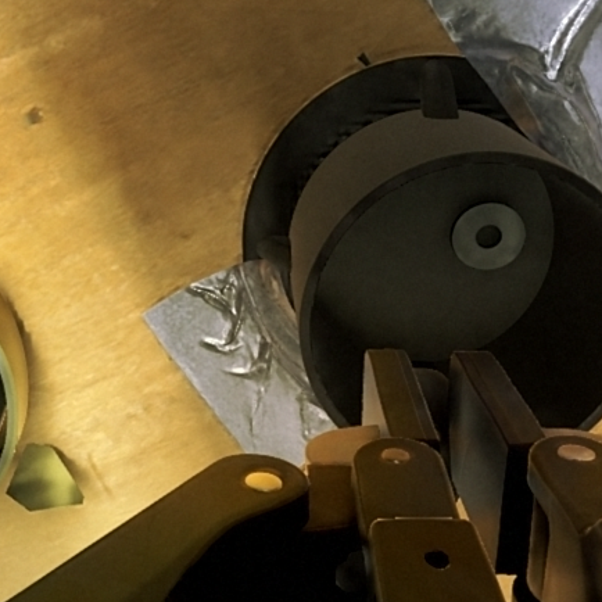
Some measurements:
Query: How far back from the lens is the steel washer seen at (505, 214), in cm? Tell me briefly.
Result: Looks like 26.7 cm.
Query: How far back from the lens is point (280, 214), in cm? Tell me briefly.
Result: Looks like 26.6 cm.
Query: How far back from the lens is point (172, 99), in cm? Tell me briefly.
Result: Looks like 26.0 cm.
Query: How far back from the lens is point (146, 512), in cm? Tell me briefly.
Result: Looks like 11.1 cm.
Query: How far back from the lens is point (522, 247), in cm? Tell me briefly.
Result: Looks like 27.0 cm.
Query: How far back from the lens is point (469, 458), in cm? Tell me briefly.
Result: Looks like 15.4 cm.
